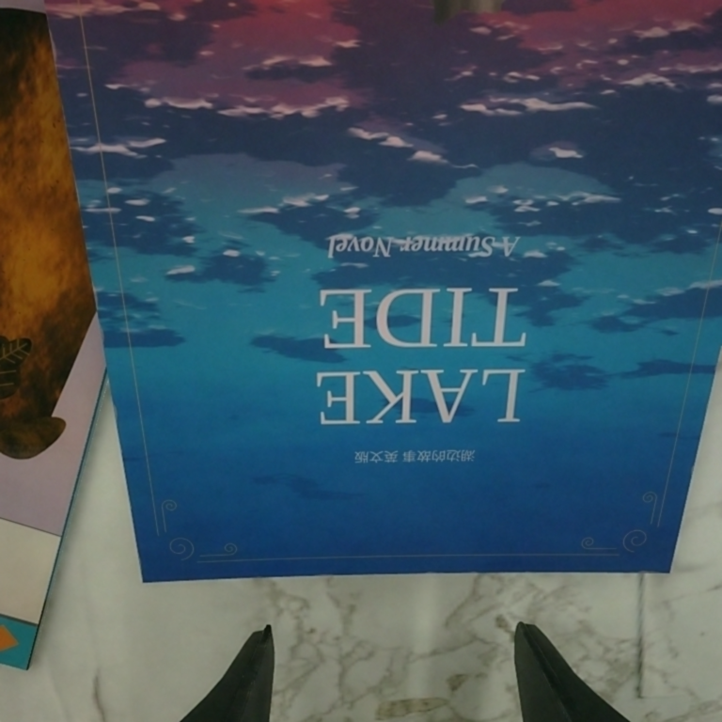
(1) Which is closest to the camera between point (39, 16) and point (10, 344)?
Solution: Point (39, 16)
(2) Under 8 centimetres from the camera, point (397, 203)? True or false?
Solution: False
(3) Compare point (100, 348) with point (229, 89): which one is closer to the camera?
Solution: Point (229, 89)
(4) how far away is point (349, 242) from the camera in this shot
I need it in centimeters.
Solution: 12.7 centimetres
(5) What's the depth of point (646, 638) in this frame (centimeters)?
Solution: 20.1 centimetres
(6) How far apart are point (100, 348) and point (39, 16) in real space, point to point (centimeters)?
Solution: 8.2 centimetres
